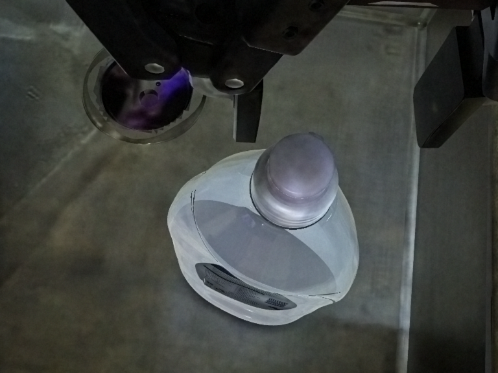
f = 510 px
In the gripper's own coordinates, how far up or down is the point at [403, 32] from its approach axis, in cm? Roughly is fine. Approximately 23 centimetres up.
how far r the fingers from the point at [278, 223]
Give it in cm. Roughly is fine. The fingertips are 4 centimetres from the point at [278, 223].
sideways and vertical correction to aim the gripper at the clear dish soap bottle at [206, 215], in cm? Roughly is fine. Translate 4 centimetres to the left and 2 centimetres down.
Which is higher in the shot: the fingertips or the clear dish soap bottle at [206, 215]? The fingertips are higher in the shot.
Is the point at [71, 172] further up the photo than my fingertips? No.
